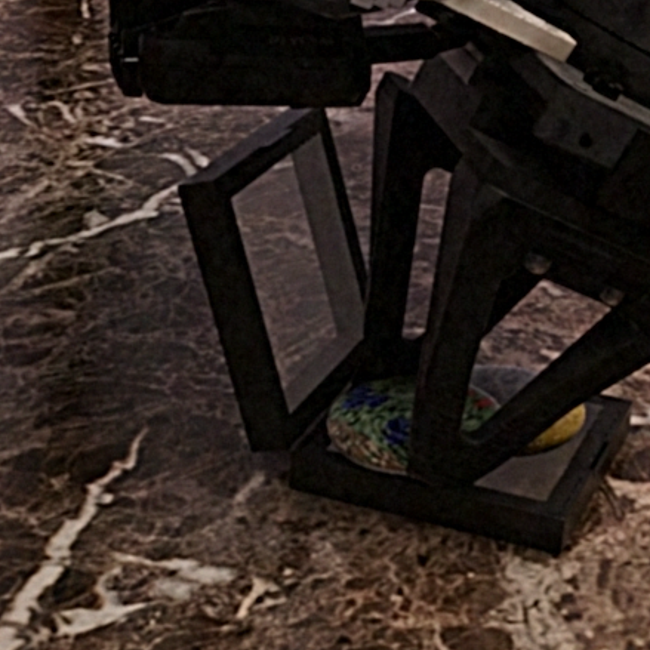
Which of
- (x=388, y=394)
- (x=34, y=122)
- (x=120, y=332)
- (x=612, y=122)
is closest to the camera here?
(x=612, y=122)

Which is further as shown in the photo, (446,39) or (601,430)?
(601,430)

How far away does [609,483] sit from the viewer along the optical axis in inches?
19.27

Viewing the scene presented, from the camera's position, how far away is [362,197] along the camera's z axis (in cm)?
66.4

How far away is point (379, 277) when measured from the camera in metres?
0.488

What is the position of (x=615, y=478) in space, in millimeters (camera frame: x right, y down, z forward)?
(73, 39, 492)

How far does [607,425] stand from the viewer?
49.6cm

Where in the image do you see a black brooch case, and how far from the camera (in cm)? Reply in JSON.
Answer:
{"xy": [268, 360], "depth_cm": 46.9}

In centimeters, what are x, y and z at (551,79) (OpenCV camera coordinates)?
(4.7, -5.1, 40.3)

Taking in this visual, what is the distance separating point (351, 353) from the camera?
0.511m

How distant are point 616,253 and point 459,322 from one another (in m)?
0.038

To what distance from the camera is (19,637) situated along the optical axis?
41.4 centimetres

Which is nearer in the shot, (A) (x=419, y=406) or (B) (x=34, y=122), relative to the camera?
(A) (x=419, y=406)

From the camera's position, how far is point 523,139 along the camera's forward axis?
43.3cm

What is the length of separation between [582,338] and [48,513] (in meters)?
0.131

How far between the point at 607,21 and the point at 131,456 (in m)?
0.161

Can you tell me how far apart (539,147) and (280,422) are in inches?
3.68

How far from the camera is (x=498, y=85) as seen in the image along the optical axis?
0.435 metres
